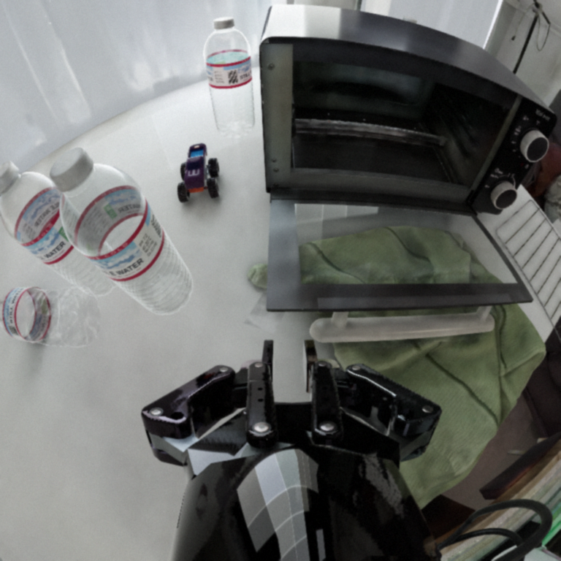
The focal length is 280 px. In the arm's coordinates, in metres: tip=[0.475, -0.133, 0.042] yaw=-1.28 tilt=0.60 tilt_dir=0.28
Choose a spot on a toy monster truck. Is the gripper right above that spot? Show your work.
Toy monster truck: at (194, 183)
Spot straight below the gripper: (285, 364)
Offset right in the image ≈ -0.110 m
Offset up in the image ≈ 0.203 m
Image right, in the arm's axes = (cos(yaw), sin(yaw)) = (cos(-1.28), sin(-1.28)) = (0.287, -0.958)
Image up, in the arm's axes = (-sin(yaw), cos(yaw)) = (0.958, 0.287)
Move = offset right × image right + offset up × image up = -0.110 × (0.287, -0.958) + 0.203 × (0.958, 0.287) = (0.163, 0.164) m
Target = tip + move = (0.475, -0.133) + (0.163, 0.164) = (0.638, 0.031) m
Distance to move = √(0.163² + 0.164²) = 0.231 m
Lined up (within 0.02 m)? 0.231 ≥ 0.02, so no
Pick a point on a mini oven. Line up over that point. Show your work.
Mini oven: at (375, 143)
Spot straight below the gripper: (285, 364)
Offset right in the image ≈ 0.139 m
Offset up in the image ≈ 0.309 m
Image right, in the arm's axes = (cos(yaw), sin(yaw)) = (cos(-1.28), sin(-1.28)) = (0.287, -0.958)
Image up, in the arm's axes = (-sin(yaw), cos(yaw)) = (0.958, 0.287)
Move = offset right × image right + offset up × image up = 0.139 × (0.287, -0.958) + 0.309 × (0.958, 0.287) = (0.336, -0.044) m
Target = tip + move = (0.475, -0.133) + (0.336, -0.044) = (0.811, -0.177) m
Distance to move = √(0.336² + (-0.044)²) = 0.339 m
Lined up to begin with (within 0.02 m)? 0.339 ≥ 0.02, so no
